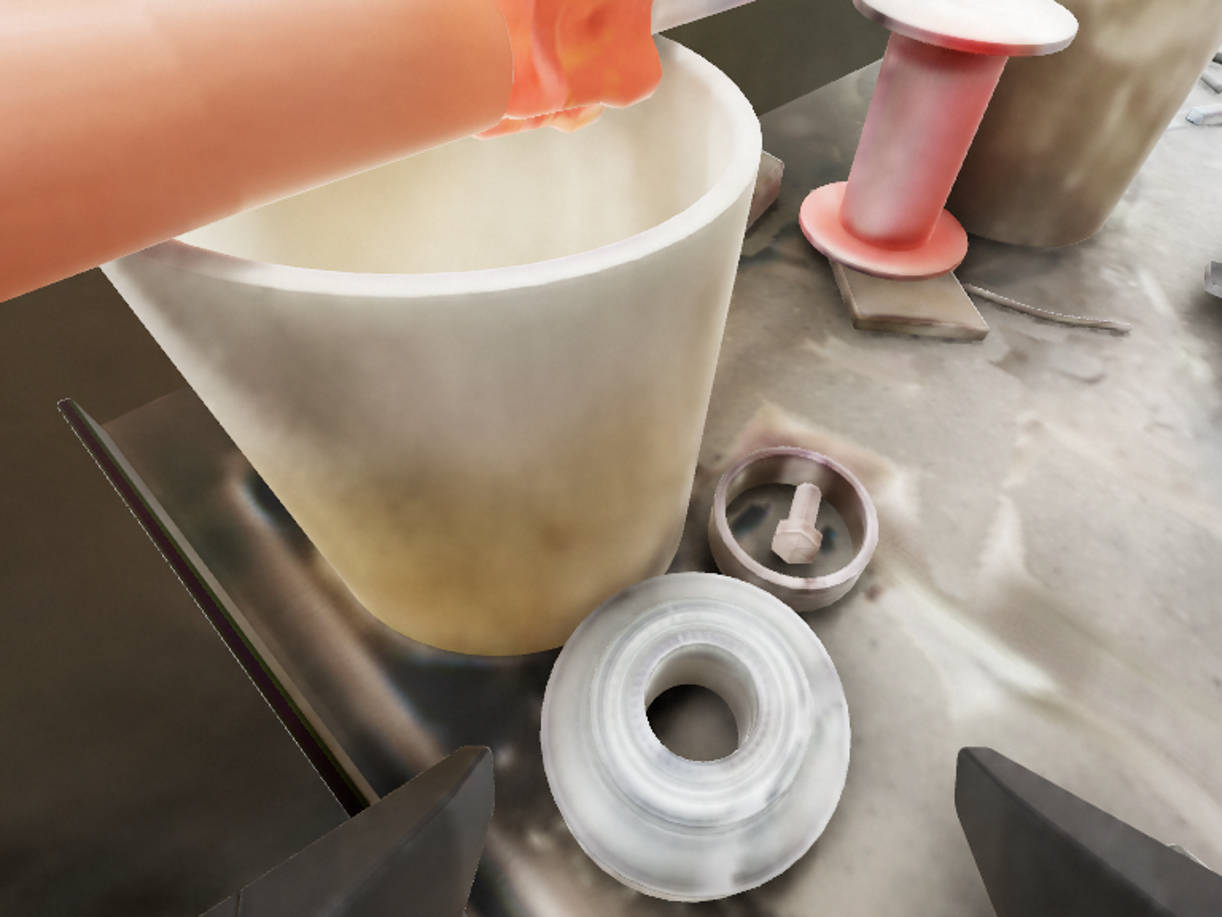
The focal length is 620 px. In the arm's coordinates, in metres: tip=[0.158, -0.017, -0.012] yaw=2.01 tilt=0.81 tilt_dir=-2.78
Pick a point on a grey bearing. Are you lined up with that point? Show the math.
Grey bearing: at (715, 631)
Spot straight below the gripper: (712, 801)
Error right in the picture ≈ -0.001 m
Error up in the picture ≈ 0.021 m
Picture right, in the arm's axes = (cos(yaw), sin(yaw)) = (cos(2.01), sin(2.01)) = (-0.425, 0.905)
Picture up, in the arm's axes = (-sin(yaw), cos(yaw)) = (-0.905, -0.425)
Move = error right × picture right + error up × picture up = -0.001 × (-0.425, 0.905) + 0.021 × (-0.905, -0.425) = (-0.019, -0.010) m
Target = tip + move = (0.158, -0.017) + (-0.019, -0.010) = (0.139, -0.027) m
Length of the move = √((-0.019)² + (-0.010)²) = 0.021 m
Lined up (within 0.02 m)? 0.021 ≥ 0.02, so no
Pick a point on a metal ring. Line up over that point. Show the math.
Metal ring: at (767, 468)
Spot straight below the gripper: (712, 801)
Error right in the picture ≈ 0.015 m
Error up in the picture ≈ 0.067 m
Picture right, in the arm's axes = (cos(yaw), sin(yaw)) = (cos(2.01), sin(2.01)) = (-0.425, 0.905)
Picture up, in the arm's axes = (-sin(yaw), cos(yaw)) = (-0.905, -0.425)
Move = error right × picture right + error up × picture up = 0.015 × (-0.425, 0.905) + 0.067 × (-0.905, -0.425) = (-0.067, -0.015) m
Target = tip + move = (0.158, -0.017) + (-0.067, -0.015) = (0.091, -0.032) m
Length of the move = √((-0.067)² + (-0.015)²) = 0.069 m
Lined up to begin with (within 0.02 m)? 0.069 ≥ 0.02, so no
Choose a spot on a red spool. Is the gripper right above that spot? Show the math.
Red spool: at (885, 188)
Spot straight below the gripper: (712, 801)
Error right in the picture ≈ 0.054 m
Error up in the picture ≈ 0.157 m
Picture right, in the arm's axes = (cos(yaw), sin(yaw)) = (cos(2.01), sin(2.01)) = (-0.425, 0.905)
Picture up, in the arm's axes = (-sin(yaw), cos(yaw)) = (-0.905, -0.425)
Move = error right × picture right + error up × picture up = 0.054 × (-0.425, 0.905) + 0.157 × (-0.905, -0.425) = (-0.165, -0.018) m
Target = tip + move = (0.158, -0.017) + (-0.165, -0.018) = (-0.007, -0.035) m
Length of the move = √((-0.165)² + (-0.018)²) = 0.166 m
Lined up (within 0.02 m)? 0.166 ≥ 0.02, so no
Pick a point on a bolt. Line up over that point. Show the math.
Bolt: at (793, 548)
Spot straight below the gripper: (712, 801)
Error right in the picture ≈ 0.019 m
Error up in the picture ≈ 0.047 m
Picture right, in the arm's axes = (cos(yaw), sin(yaw)) = (cos(2.01), sin(2.01)) = (-0.425, 0.905)
Picture up, in the arm's axes = (-sin(yaw), cos(yaw)) = (-0.905, -0.425)
Move = error right × picture right + error up × picture up = 0.019 × (-0.425, 0.905) + 0.047 × (-0.905, -0.425) = (-0.051, -0.003) m
Target = tip + move = (0.158, -0.017) + (-0.051, -0.003) = (0.107, -0.020) m
Length of the move = √((-0.051)² + (-0.003)²) = 0.051 m
Lined up to begin with (within 0.02 m)? 0.051 ≥ 0.02, so no
